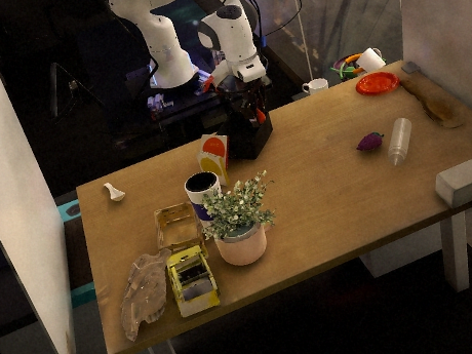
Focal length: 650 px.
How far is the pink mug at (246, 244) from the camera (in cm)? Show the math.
True size ≈ 11.6 cm
Endpoints: (221, 255), (265, 237)
Apparent size = √((265 - 221)² + (255 - 237)²) = 48 px
Depth = focal length × true size / apparent size = 650 × 11.6 / 48 = 157.1 cm
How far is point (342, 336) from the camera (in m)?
2.267
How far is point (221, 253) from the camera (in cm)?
161.7
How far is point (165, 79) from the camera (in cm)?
233.8
